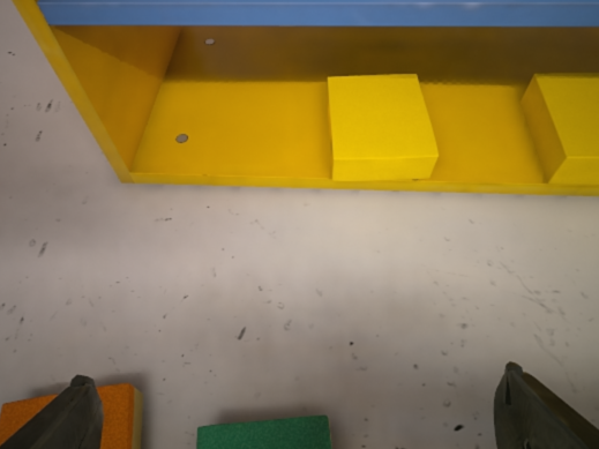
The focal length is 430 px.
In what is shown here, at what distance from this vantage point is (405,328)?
266 mm

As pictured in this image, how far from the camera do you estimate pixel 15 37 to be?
0.446 metres

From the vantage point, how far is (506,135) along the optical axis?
0.332 metres

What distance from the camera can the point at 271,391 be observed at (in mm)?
249

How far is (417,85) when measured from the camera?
326 mm

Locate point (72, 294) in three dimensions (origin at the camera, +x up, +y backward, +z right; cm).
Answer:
(-4.7, -28.5, -15.1)

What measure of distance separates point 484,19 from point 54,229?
30.5 centimetres

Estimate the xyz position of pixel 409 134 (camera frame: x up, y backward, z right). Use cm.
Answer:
(6.3, -30.0, 7.6)

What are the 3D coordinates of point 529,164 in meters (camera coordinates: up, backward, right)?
(0.044, -0.316, 0.168)

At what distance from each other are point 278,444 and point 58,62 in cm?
23.8

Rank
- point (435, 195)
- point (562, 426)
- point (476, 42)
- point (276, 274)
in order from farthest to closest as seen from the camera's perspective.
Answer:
1. point (476, 42)
2. point (435, 195)
3. point (276, 274)
4. point (562, 426)

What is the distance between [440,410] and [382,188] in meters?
0.153

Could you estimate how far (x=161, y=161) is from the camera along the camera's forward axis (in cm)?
32.8

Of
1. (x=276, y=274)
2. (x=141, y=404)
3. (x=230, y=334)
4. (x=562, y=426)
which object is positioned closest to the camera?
(x=562, y=426)

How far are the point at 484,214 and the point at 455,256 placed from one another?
1.72 inches

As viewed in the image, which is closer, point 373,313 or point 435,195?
point 373,313

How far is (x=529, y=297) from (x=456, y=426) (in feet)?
0.315

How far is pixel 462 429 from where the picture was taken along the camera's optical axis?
0.771 ft

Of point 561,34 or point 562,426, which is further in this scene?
point 561,34

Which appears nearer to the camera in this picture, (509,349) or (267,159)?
(509,349)

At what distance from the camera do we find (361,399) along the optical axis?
24.5 cm

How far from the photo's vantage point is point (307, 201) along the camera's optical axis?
0.321 meters

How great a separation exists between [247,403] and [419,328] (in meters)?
0.112
